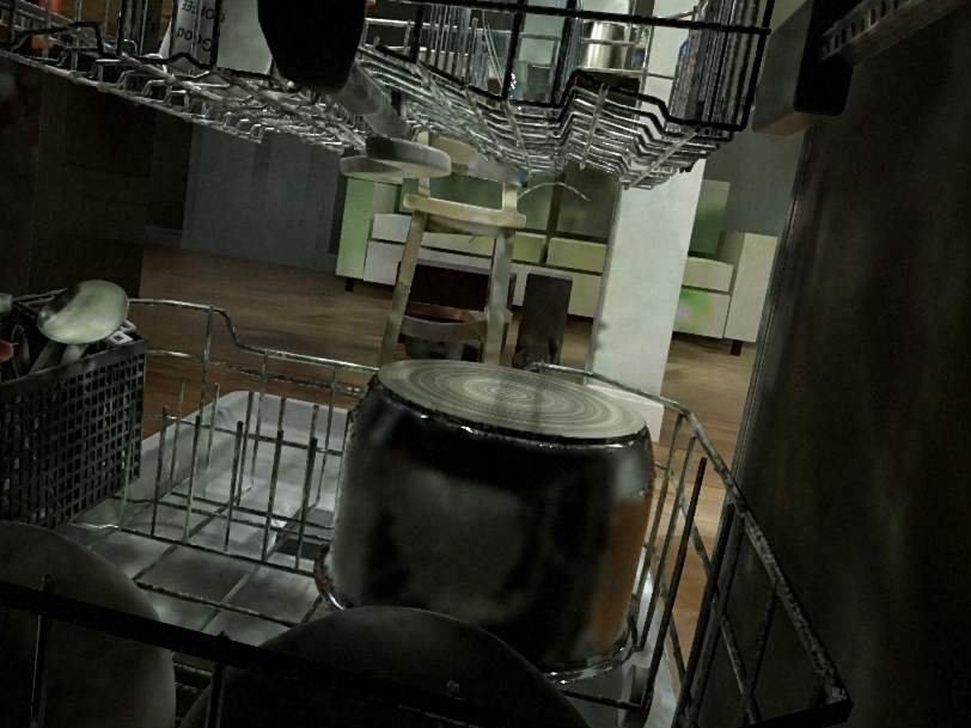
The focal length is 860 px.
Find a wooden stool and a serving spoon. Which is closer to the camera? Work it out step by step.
Wooden stool: at (453, 221), depth ≈ 246.0 cm
Serving spoon: at (104, 309), depth ≈ 63.8 cm
Comparison: 63.8 < 246.0
Answer: serving spoon
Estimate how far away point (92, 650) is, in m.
0.360
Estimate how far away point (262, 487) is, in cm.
98.4
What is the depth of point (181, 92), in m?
0.747
